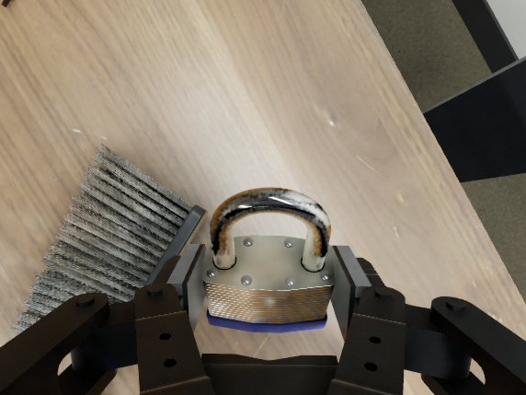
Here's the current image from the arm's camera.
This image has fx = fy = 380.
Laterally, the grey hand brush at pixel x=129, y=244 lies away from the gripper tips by 9 centimeters to the left.
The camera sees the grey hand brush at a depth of 24 centimeters.
